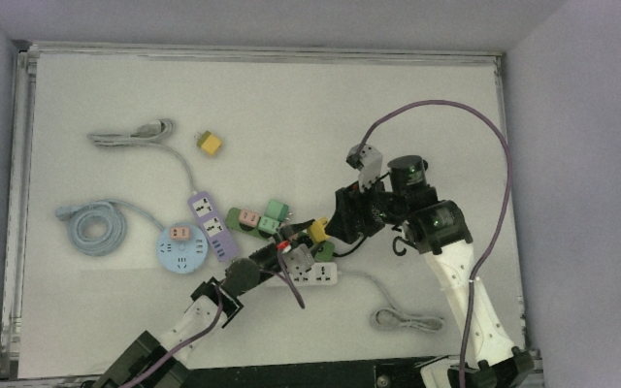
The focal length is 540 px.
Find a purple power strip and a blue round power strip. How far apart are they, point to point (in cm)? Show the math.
Purple power strip: pixel (228, 245), depth ≈ 117.9 cm
Blue round power strip: pixel (167, 253), depth ≈ 116.1 cm
Difference in the image plane ≈ 12.9 cm
Depth difference = 117.9 − 116.1 = 1.8 cm
Straight-line distance = √(difference in the image plane² + depth difference²) = √(12.9² + 1.8²) = 13.0 cm
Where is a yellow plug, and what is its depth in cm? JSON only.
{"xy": [205, 141], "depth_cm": 122.2}
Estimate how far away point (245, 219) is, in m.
1.148
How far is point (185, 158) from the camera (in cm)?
123.6
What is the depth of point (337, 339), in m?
1.201
